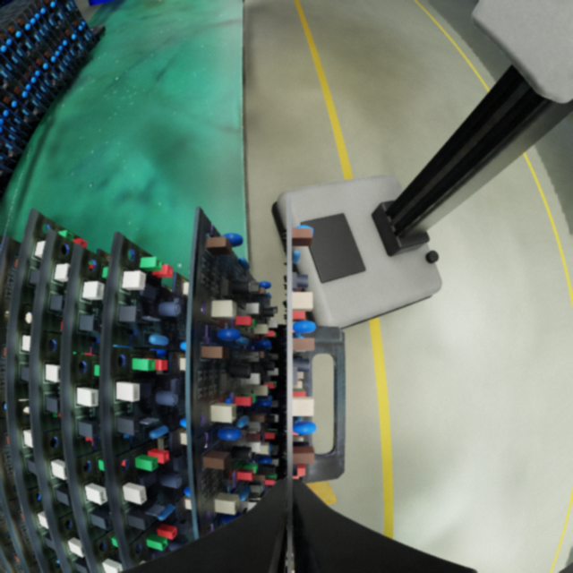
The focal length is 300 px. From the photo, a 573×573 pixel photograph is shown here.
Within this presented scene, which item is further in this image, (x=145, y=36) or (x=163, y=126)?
(x=145, y=36)

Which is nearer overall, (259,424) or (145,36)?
(259,424)

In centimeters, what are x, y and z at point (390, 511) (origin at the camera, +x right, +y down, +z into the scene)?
(40.7, 87.9, 86.9)

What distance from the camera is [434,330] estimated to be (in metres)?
1.06

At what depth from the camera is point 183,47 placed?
1.189 ft

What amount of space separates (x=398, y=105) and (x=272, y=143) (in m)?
0.81

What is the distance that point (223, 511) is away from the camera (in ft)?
0.30

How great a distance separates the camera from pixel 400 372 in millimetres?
1008

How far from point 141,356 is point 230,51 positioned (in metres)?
0.48

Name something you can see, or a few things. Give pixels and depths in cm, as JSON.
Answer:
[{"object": "circuit board panel", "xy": [304, 452], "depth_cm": 8.9}]

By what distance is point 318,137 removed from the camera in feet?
3.98

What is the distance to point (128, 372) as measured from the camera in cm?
9.6

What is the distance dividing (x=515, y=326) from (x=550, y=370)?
0.41m

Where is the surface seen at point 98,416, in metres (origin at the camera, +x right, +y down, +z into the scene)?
(-0.076, 0.052, 0.094)

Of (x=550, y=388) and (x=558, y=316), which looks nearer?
(x=550, y=388)

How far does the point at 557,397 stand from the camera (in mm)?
1065

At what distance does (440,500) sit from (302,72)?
2187 millimetres

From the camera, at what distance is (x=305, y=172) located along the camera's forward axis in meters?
1.16
